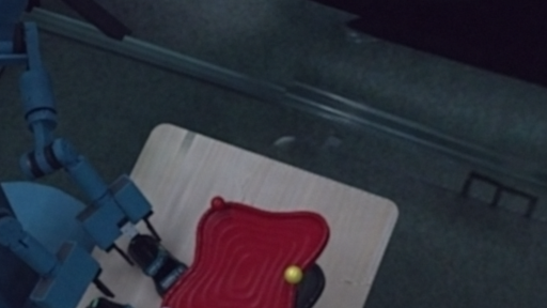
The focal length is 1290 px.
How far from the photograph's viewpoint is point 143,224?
9.360ft

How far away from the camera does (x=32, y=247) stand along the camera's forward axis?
2519mm

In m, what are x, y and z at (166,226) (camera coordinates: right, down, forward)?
(-0.238, 0.160, 2.849)

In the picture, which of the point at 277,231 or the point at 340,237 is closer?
the point at 277,231

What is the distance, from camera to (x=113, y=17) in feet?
12.293

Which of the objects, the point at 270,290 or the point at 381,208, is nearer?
the point at 270,290

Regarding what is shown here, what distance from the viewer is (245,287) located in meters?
2.373

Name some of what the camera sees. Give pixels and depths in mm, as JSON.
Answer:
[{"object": "shoe rack", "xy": [240, 261], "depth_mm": 2412}]

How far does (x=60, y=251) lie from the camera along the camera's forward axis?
8.582 ft

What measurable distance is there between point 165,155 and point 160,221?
0.166 metres

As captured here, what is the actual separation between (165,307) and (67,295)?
0.269 m

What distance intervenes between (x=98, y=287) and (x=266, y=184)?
458 mm

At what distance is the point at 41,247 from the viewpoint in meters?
2.538

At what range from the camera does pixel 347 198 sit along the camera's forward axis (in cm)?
287.0

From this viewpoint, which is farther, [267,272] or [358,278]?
[358,278]

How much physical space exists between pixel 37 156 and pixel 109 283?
36.8 cm

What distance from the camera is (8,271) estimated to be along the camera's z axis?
2.932m

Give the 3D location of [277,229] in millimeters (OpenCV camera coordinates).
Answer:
(7, 141, 2416)
